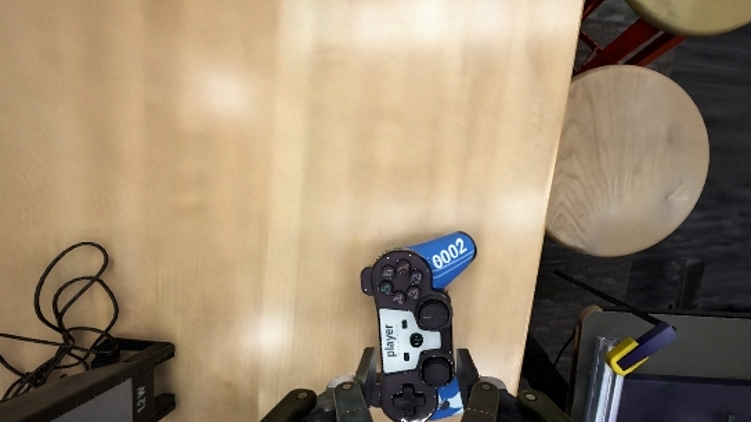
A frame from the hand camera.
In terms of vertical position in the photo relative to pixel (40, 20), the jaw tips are further down.
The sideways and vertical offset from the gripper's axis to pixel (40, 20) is 29.5 centimeters to the left and 23.4 centimeters up.
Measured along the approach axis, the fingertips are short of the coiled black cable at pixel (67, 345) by 6.6 centimeters.
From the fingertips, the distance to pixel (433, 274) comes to 6.5 centimeters.
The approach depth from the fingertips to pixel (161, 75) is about 9.4 centimeters.
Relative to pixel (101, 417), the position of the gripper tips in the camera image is higher.
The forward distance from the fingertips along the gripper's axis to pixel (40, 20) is 9.4 centimeters.
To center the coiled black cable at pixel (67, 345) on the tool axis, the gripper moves 28.5 centimeters to the left and 2.3 centimeters down.
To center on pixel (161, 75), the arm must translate left.
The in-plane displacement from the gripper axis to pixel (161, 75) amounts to 20.5 centimeters to the left and 19.3 centimeters up.
